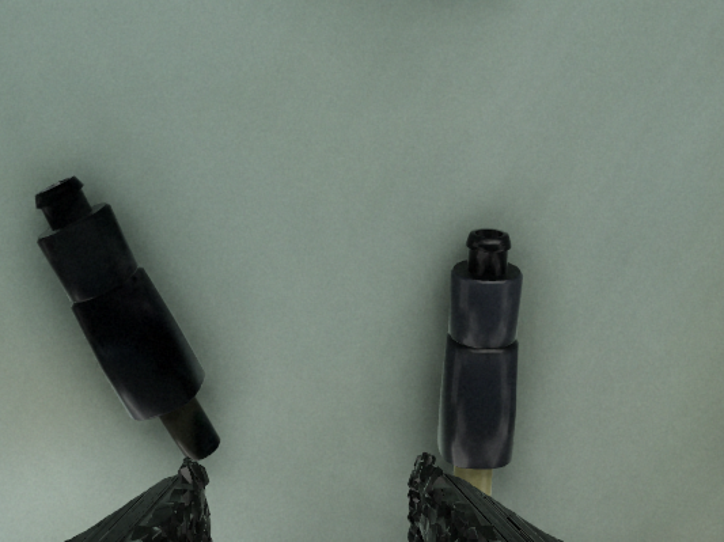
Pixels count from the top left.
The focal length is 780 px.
Compute the real length of the connector sleeve at (118, 328). Round it.
roughly 7 centimeters
the connector sleeve at (118, 328), width
Round it.
roughly 2 centimeters
At what distance from the camera does the connector sleeve at (118, 328) appear? Round it.
roughly 16 centimeters
